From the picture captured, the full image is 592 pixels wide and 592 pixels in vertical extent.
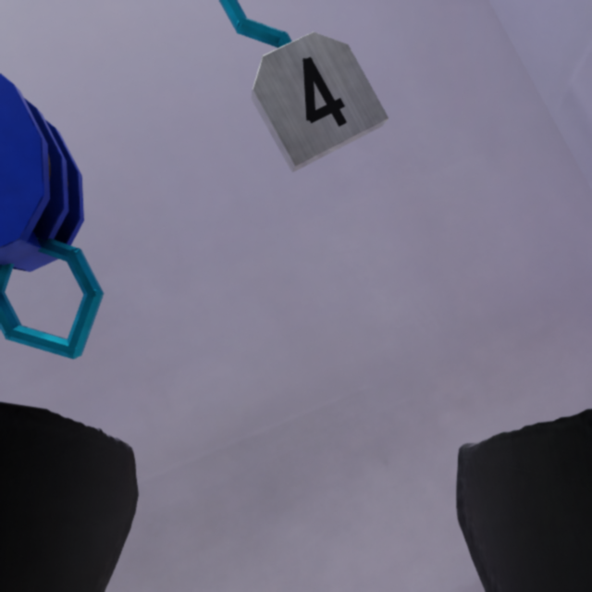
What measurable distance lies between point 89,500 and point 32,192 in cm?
8.4

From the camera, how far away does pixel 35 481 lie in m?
0.045

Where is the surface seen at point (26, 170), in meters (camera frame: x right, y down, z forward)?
(-0.066, -0.031, 0.111)

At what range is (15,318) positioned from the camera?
122 mm

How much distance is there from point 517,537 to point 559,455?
0.050 ft

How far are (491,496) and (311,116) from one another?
0.373 feet

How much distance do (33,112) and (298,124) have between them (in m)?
0.074

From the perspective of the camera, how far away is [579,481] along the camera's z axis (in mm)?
41

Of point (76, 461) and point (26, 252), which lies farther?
point (26, 252)

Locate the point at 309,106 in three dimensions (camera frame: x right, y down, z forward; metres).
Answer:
(0.004, -0.057, 0.136)

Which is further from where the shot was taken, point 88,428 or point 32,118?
point 32,118

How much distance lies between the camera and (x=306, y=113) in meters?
0.136

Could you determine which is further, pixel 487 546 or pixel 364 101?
pixel 364 101

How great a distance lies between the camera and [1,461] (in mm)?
40

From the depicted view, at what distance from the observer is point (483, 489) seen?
0.061m

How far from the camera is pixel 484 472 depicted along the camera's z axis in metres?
0.060

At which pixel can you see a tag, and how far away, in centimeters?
[294, 106], 13.6 centimeters

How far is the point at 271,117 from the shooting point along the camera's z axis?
0.134 metres
